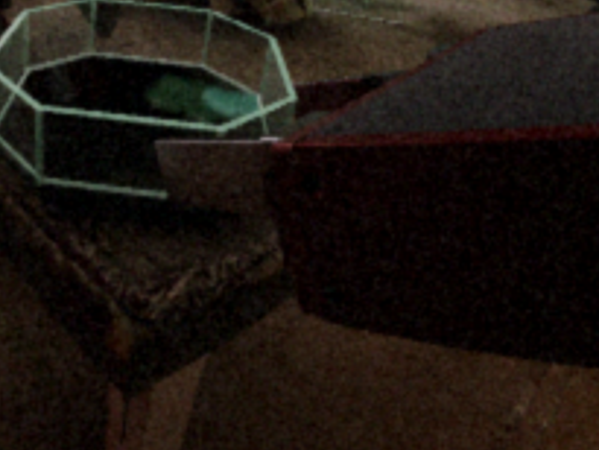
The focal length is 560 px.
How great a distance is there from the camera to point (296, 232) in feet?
0.403

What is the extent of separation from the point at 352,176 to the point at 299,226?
0.062 ft

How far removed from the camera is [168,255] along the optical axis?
210 millimetres

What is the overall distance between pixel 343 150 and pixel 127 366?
11.7cm

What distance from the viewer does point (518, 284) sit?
9.7 cm

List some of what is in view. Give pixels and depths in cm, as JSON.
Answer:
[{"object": "octagonal container", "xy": [103, 127], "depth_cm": 19.4}]

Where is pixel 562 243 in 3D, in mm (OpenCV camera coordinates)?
(45, 5, 89)

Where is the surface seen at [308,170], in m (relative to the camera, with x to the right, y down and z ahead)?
(0.002, -0.011, 0.114)

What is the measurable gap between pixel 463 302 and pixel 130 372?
121 mm

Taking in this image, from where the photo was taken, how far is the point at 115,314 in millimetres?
182

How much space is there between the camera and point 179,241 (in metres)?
0.218

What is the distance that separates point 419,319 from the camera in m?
0.113

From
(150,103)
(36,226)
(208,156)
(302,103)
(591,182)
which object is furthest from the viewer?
(150,103)

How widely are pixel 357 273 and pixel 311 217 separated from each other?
1.5cm

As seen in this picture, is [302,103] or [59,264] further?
[302,103]

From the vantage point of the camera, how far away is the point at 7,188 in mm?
214

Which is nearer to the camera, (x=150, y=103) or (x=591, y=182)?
(x=591, y=182)

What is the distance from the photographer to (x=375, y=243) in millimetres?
112
